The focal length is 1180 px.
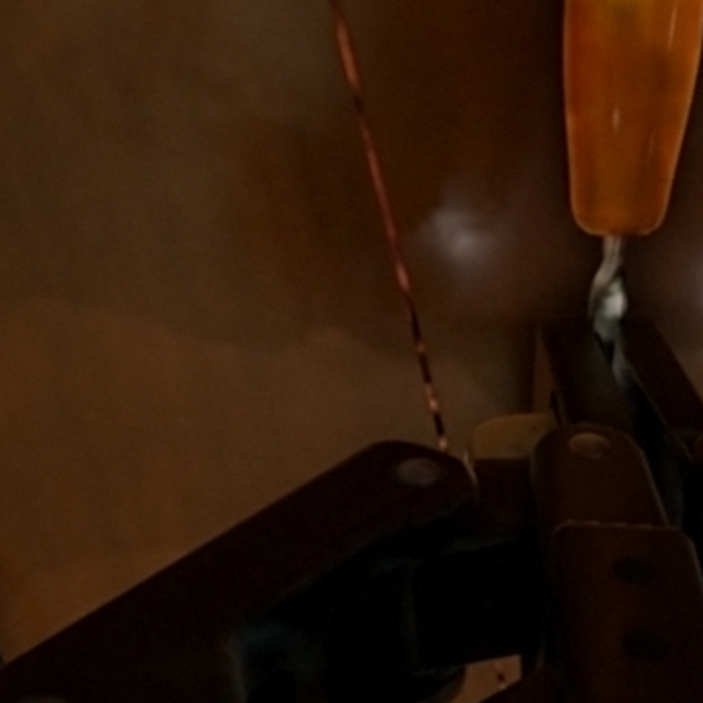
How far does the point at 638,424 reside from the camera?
0.144m

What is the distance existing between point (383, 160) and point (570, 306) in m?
0.034

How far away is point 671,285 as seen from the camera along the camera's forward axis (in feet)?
0.553

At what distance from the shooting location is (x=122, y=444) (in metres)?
0.180

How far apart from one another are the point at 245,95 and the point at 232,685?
9.3 centimetres

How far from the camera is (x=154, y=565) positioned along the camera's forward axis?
188 millimetres

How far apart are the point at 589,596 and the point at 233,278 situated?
3.57 inches

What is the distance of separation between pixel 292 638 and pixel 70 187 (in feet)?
0.283

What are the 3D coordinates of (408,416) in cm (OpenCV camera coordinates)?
(0.9, 1.0, 17.7)

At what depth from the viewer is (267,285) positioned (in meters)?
0.170

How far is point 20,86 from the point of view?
160 millimetres

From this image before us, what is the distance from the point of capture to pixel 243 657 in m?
0.095

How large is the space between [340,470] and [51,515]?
0.083 meters

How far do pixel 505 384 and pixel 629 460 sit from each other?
5.5cm

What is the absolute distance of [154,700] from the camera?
0.282ft

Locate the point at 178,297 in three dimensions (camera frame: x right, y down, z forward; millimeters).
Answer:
(-25, -8, 171)

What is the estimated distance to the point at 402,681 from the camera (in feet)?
0.403

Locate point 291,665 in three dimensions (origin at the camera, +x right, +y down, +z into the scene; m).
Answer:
(-0.005, 0.027, 0.102)
